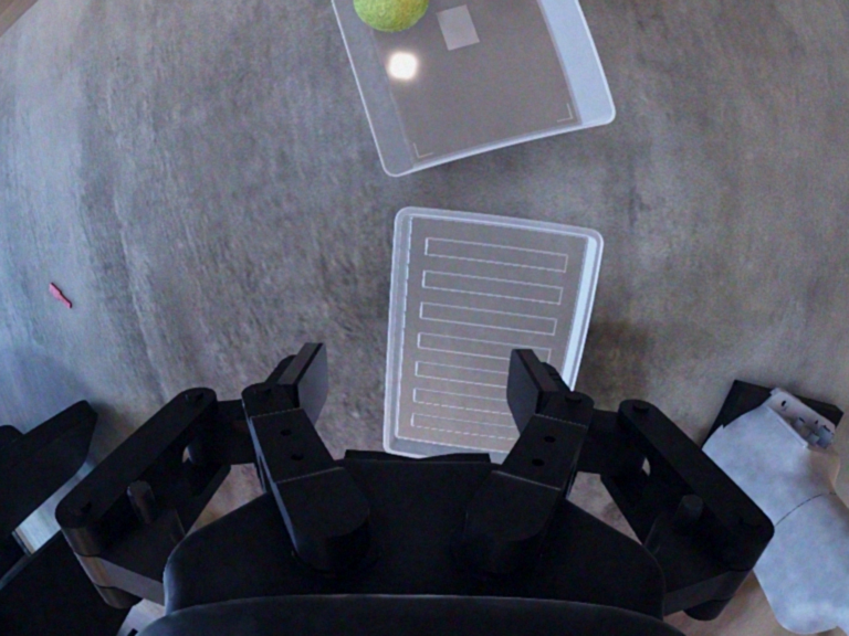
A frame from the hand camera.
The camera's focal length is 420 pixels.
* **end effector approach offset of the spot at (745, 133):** 7.5 inches
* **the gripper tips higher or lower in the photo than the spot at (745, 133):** lower
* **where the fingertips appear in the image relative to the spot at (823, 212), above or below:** below
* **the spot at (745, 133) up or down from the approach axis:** up
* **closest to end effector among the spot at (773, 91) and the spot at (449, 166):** the spot at (449, 166)
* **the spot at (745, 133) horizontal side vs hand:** right
